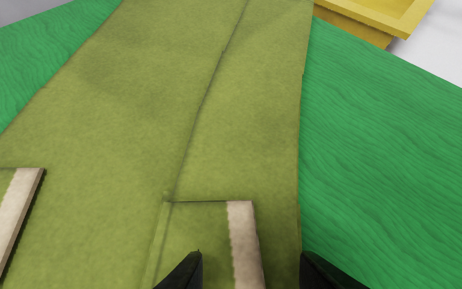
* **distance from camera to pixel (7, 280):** 11 cm
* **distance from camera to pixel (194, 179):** 13 cm
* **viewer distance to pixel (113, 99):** 17 cm
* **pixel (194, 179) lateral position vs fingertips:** 3 cm left
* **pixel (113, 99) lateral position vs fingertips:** 11 cm left
